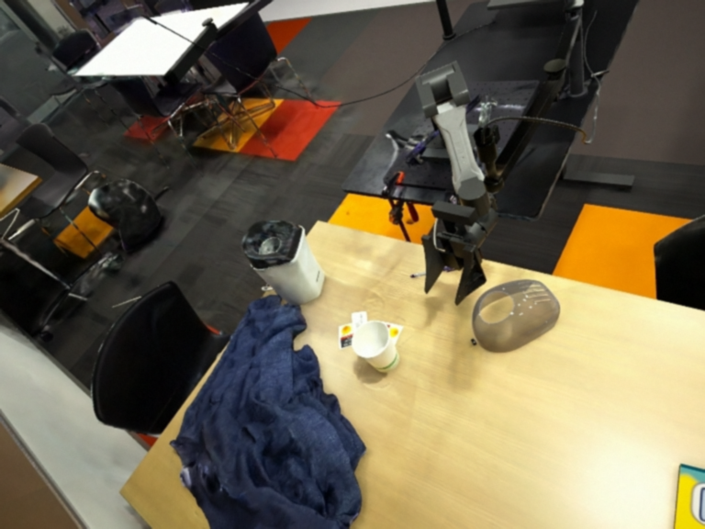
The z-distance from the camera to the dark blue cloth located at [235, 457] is nine hundred eighty-five millimetres.
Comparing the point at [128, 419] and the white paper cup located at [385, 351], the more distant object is the point at [128, 419].
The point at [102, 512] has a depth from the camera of one thousand eighty-two millimetres.
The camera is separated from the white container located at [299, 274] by one thousand one hundred seventy-nine millimetres.
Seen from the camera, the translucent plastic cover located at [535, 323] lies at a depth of nine hundred thirty-one millimetres.
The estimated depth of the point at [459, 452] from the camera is eight hundred ninety-four millimetres.
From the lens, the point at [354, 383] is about one thousand seventy-three millimetres away.
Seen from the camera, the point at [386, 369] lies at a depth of one thousand forty-four millimetres.
